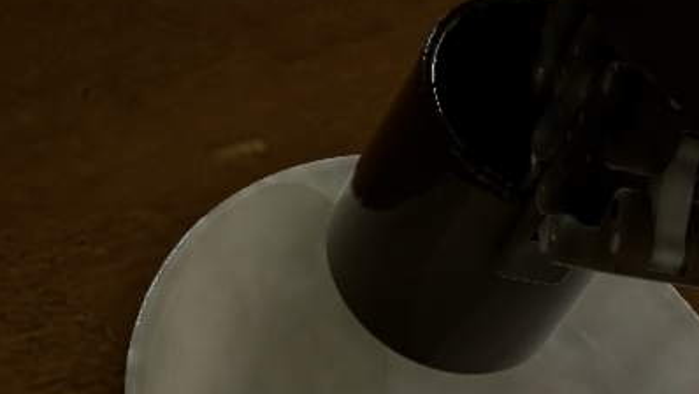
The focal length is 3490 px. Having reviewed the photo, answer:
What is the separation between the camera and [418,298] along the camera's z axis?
1.061 meters

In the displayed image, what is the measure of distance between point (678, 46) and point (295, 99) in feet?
1.000

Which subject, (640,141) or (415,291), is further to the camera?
(415,291)

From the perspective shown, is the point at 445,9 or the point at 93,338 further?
the point at 445,9

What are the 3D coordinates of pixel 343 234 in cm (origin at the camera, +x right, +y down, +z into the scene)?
(-0.2, 1.2, 108.1)

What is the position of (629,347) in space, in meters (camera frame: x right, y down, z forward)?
(0.093, 0.050, 1.157)

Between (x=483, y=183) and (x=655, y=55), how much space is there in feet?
0.388

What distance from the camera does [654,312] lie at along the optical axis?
1.158 metres

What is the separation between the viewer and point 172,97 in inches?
46.11

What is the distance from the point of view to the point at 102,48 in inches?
46.15

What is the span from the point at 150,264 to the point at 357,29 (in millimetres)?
136

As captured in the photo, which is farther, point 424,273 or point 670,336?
point 670,336

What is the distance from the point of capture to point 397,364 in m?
1.130

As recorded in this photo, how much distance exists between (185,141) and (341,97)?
6.4cm

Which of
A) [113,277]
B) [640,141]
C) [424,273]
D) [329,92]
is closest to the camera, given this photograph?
[640,141]

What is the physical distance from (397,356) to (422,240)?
96 mm

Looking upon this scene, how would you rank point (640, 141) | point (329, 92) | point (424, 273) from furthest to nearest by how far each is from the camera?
point (329, 92), point (424, 273), point (640, 141)

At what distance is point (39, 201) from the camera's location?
1128 mm

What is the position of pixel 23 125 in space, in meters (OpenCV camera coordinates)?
(-0.106, -0.023, 1.143)

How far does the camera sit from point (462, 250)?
1038 millimetres

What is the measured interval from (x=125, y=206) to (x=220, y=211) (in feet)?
0.142

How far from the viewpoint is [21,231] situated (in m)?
1.120

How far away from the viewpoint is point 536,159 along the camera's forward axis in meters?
1.019
